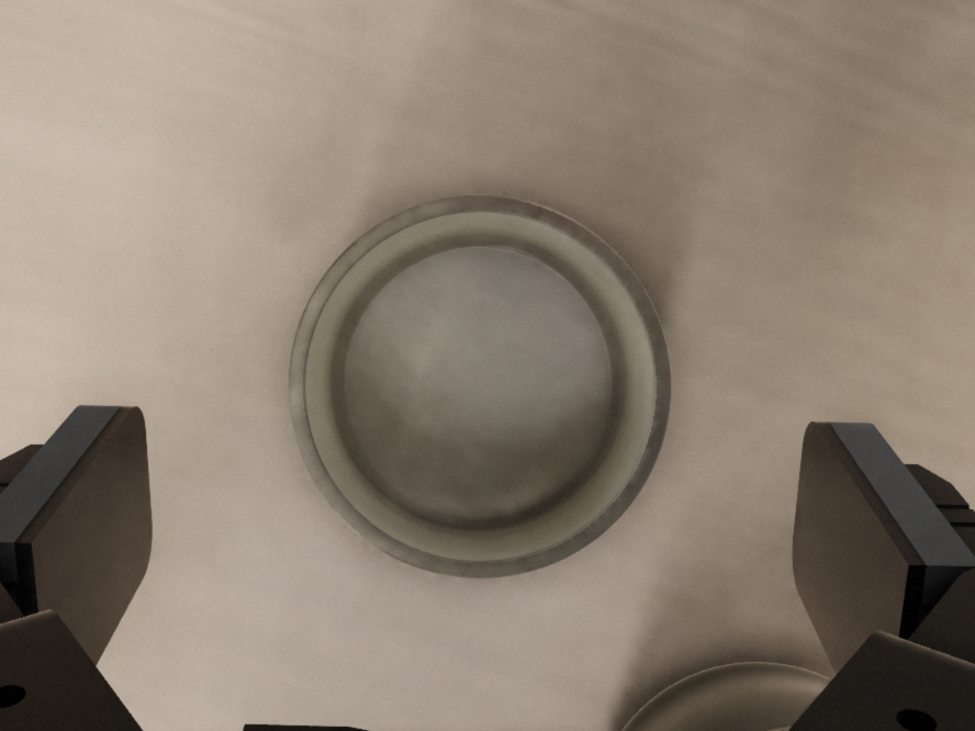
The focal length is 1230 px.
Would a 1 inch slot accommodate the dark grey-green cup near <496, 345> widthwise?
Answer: no
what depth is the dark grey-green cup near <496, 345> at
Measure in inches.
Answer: roughly 8.4 inches
